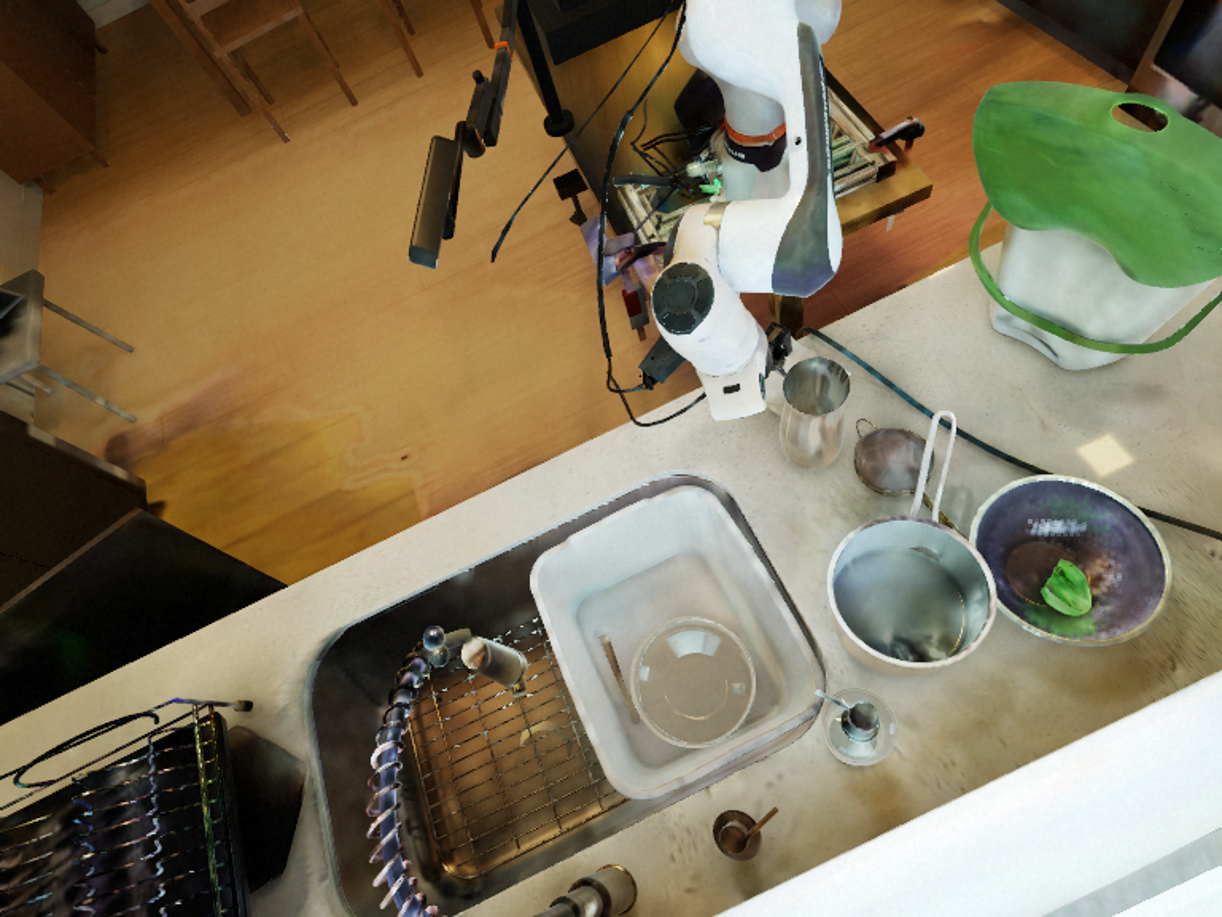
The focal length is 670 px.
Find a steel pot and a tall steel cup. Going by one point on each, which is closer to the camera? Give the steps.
Steel pot: pixel (891, 570), depth ~ 84.4 cm
Tall steel cup: pixel (809, 411), depth ~ 94.7 cm
Comparison: 84.4 < 94.7
Closer: steel pot
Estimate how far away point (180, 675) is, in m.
1.011
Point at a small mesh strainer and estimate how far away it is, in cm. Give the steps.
Pixel: (896, 457)
Opposite edges: (878, 493), (892, 428)
Span in the image = sqrt((892 - 878)**2 + (493 - 428)**2) = 66 px
Real span ~ 8.8 cm
Depth = focal length * real span / span in the image = 670 * 8.8 / 66 = 89.3 cm
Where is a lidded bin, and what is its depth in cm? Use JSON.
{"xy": [1119, 215], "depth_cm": 63.0}
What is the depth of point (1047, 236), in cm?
78.2
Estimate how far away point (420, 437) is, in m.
2.252
